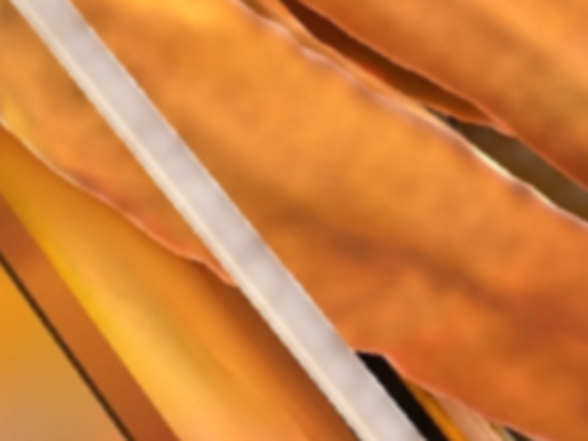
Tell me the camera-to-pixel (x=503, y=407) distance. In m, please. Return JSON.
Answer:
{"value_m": 0.319}
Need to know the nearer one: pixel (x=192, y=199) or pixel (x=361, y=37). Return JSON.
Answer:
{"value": "pixel (x=192, y=199)"}
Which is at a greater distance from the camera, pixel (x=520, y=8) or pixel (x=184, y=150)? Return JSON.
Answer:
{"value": "pixel (x=520, y=8)"}
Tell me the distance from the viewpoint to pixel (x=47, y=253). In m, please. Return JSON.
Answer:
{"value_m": 0.276}
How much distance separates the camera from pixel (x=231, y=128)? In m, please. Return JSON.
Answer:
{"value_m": 0.280}
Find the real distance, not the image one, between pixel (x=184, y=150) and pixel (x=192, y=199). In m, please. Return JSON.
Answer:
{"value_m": 0.007}
